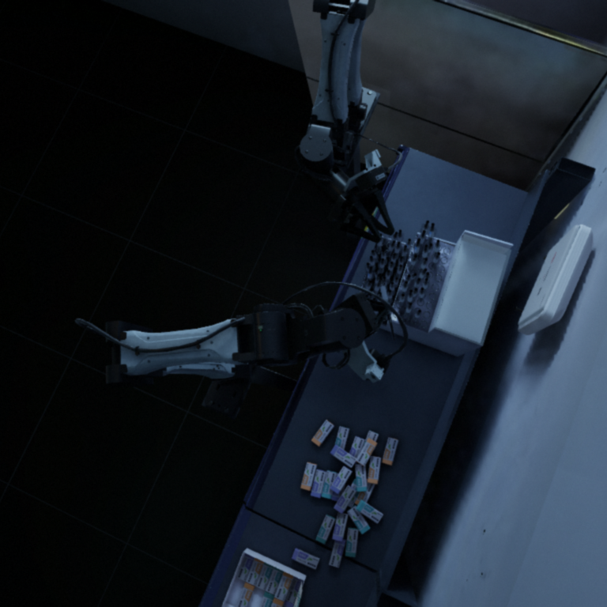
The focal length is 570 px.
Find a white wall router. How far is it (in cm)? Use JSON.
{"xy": [553, 270], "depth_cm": 91.9}
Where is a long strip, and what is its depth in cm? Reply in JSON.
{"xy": [280, 434], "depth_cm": 122.8}
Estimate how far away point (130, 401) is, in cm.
252.6
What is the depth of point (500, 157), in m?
2.036
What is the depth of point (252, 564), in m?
1.171
